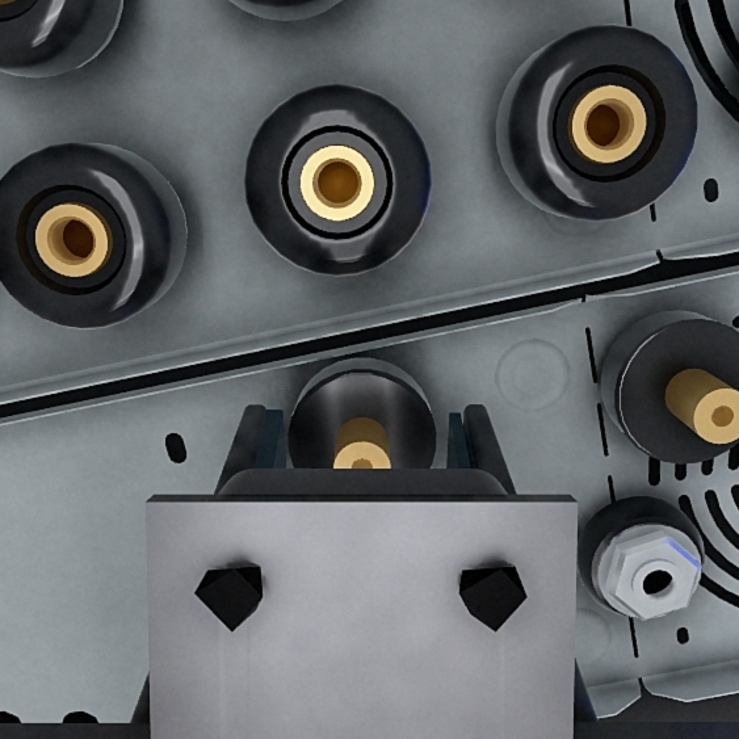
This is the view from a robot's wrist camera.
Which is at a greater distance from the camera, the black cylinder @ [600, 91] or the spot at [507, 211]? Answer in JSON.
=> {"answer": "spot at [507, 211]"}
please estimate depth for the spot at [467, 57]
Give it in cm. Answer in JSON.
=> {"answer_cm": 15.9}
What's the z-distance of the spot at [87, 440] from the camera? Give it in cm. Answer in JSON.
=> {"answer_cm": 19.2}
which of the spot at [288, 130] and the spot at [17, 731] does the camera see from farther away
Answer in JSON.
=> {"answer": "spot at [288, 130]"}
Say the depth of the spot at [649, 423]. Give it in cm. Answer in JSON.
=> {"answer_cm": 17.5}
